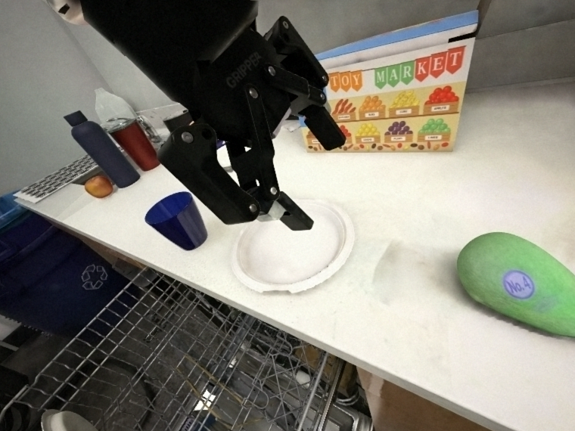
* **the apple near column 99, row 184 vs the green toy fruit near column 550, row 293 farther:** the apple
* **depth reading for the navy blue bottle near column 120, row 175:** 0.69 m
* **farther item, the checkered board near column 73, row 170 vs the blue cup near column 177, row 219:** the checkered board
